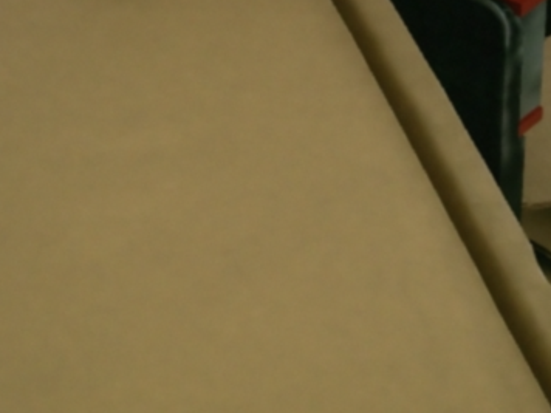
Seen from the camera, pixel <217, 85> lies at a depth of 33.1 cm.
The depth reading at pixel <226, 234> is 31.0 cm.
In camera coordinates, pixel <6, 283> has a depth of 30.1 cm.
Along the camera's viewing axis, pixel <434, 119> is 32.6 cm out.
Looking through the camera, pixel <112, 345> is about 29.4 cm away.
